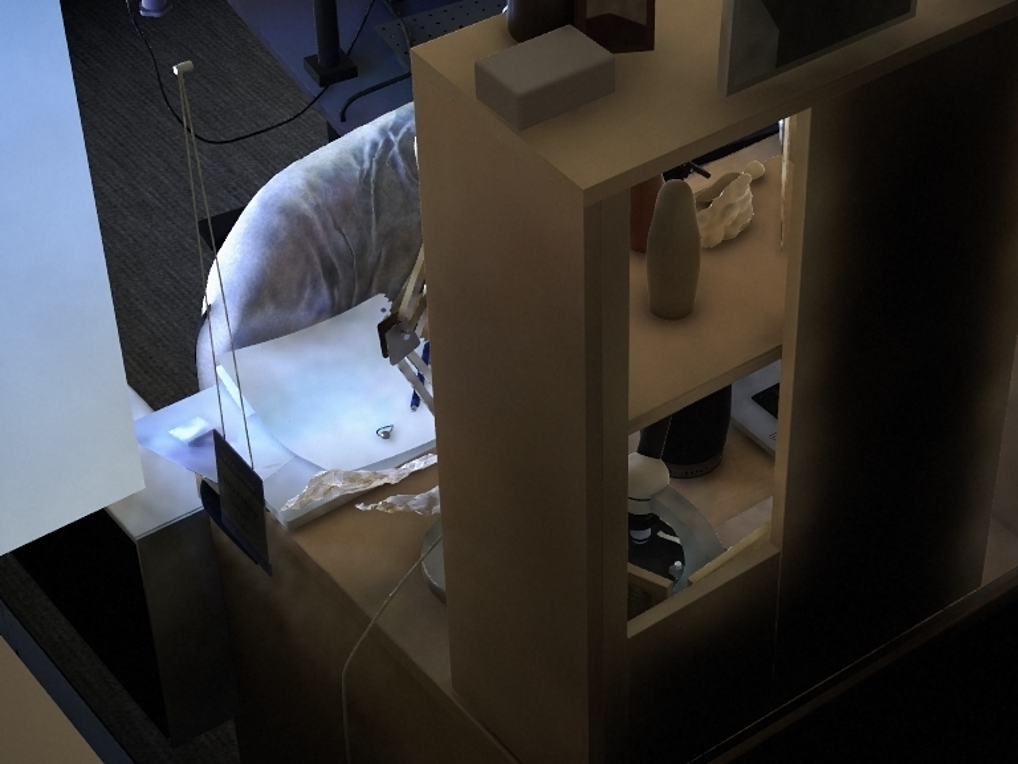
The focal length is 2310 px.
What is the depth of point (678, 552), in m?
2.332
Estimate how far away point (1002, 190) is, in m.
2.102
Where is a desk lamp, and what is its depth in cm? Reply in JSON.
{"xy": [400, 329], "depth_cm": 221.3}
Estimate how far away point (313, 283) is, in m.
2.760
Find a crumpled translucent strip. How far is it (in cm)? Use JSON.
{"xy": [347, 480], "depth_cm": 251.0}
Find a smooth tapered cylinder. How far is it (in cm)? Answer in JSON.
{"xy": [675, 224], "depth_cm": 198.9}
